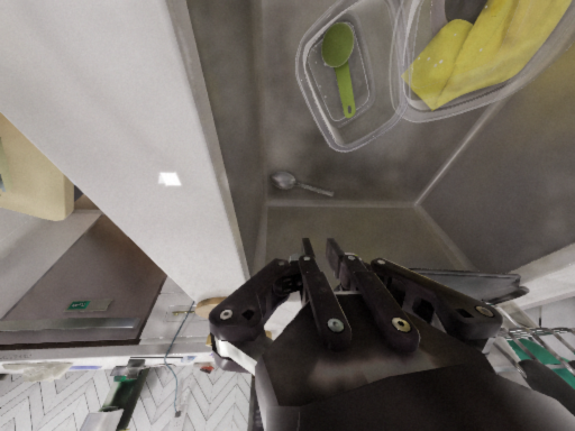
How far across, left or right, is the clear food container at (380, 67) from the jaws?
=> Approximately 3.9 inches right.
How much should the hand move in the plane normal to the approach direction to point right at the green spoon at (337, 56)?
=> To line the gripper up with the green spoon at (337, 56) in its own frame, it should move 1.6 inches right and 8.4 inches up.
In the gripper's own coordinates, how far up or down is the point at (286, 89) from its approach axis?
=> The TCP, moving up or down in the gripper's frame to center on the point at (286, 89), needs to go 7.4 inches up.
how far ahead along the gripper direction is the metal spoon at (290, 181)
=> Close to 8.8 inches.
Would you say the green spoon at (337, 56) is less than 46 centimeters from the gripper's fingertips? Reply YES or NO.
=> YES
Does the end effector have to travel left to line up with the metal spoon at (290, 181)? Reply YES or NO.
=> YES
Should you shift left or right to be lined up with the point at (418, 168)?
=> It's right for the point at (418, 168).
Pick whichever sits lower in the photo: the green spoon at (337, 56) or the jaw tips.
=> The jaw tips are lower in the photo.
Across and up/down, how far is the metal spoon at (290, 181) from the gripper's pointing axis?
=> It's 0.6 inches left and 1.7 inches up in the gripper's frame.
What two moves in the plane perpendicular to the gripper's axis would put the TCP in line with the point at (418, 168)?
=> To center the point at (418, 168) on the tool axis, the gripper moves 10.4 inches right and 2.7 inches up.
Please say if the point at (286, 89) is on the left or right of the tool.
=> For the point at (286, 89), it's left.
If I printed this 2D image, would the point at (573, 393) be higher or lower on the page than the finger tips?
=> In the 2D image, the point at (573, 393) appears lower than the finger tips.
